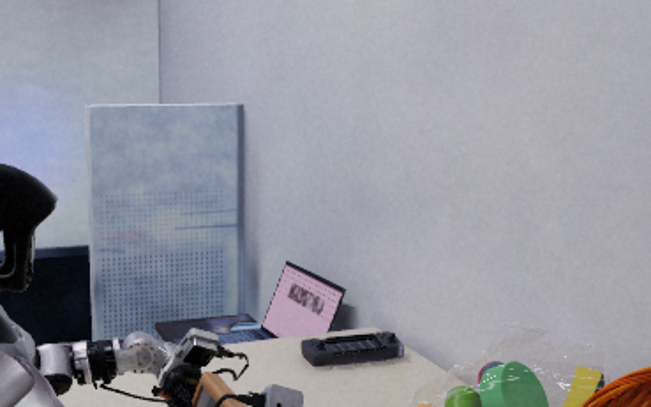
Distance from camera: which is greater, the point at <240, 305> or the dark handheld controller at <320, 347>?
the point at <240, 305>
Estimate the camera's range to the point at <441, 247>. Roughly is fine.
about 1.8m
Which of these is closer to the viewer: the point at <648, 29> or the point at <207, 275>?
the point at <648, 29>
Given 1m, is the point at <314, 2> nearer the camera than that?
no
